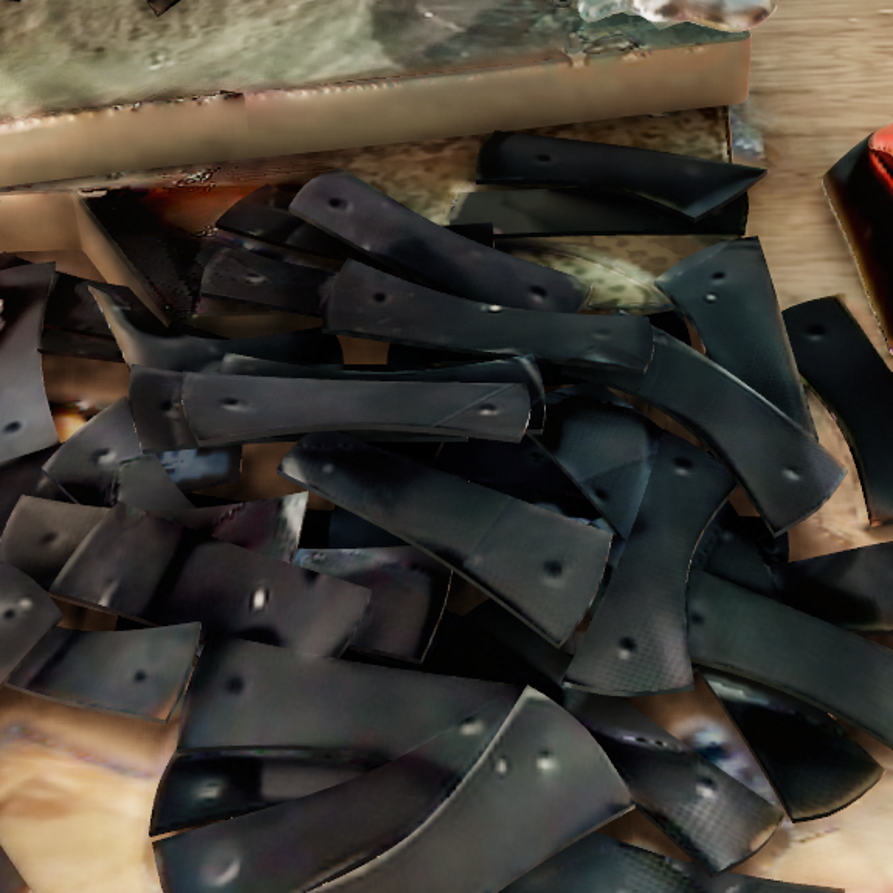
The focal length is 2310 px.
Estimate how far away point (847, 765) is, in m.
0.391
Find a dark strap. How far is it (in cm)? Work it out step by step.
Location: (489, 330)
Edges: (328, 294), (652, 342)
Span in the image = √((652 - 328)² + (342 - 294)²) = 328 px
Physical span ≈ 6.4 cm
Distance from the camera = focal length × physical span / span in the image = 2310 × 6.4 / 328 = 45.1 cm
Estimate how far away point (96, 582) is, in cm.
42.1
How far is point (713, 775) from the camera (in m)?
0.387
